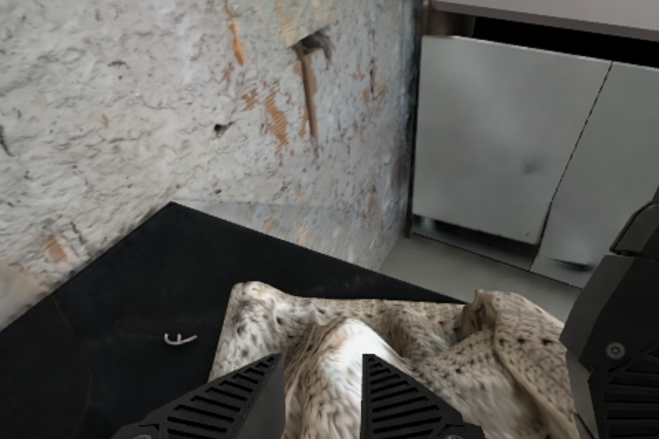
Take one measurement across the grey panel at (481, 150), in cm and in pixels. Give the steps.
True size ≈ 39.9 cm
Edge pixels: (416, 140), (566, 164)
Apparent size = sqrt((566 - 416)^2 + (164 - 140)^2) = 152 px
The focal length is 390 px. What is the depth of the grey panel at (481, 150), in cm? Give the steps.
Depth = focal length * true size / apparent size = 390 * 39.9 / 152 = 102.4 cm
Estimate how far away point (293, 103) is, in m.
0.62
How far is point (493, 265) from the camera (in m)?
1.35
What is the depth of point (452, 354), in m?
0.25
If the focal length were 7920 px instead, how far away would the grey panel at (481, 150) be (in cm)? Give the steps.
Depth = focal length * true size / apparent size = 7920 * 39.9 / 152 = 2079.0 cm
